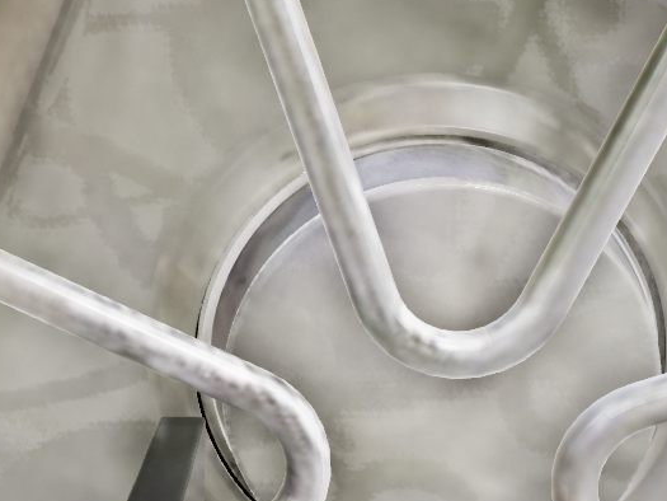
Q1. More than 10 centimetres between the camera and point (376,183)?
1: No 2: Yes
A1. 2

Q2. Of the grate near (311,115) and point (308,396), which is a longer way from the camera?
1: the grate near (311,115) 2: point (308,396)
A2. 2

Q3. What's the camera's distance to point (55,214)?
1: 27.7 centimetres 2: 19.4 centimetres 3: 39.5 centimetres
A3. 2

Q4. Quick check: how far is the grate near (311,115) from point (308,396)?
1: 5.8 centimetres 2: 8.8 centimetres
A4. 1

